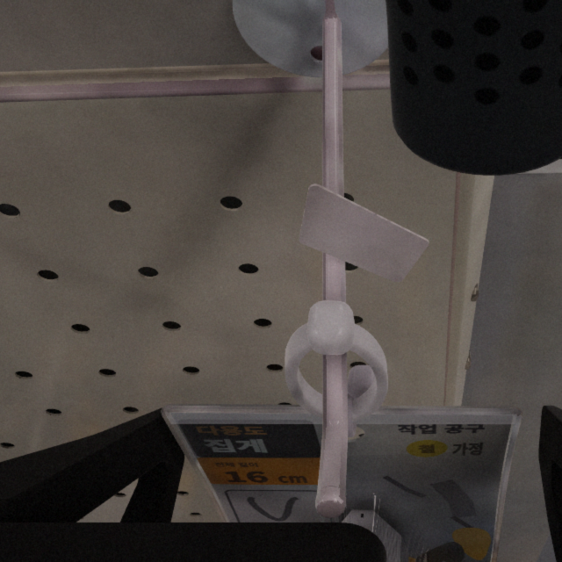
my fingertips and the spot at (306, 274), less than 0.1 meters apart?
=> yes
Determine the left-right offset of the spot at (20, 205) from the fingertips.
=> 0.09 meters left
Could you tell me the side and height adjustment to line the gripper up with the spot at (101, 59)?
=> 0.06 meters left, then 0.08 meters up
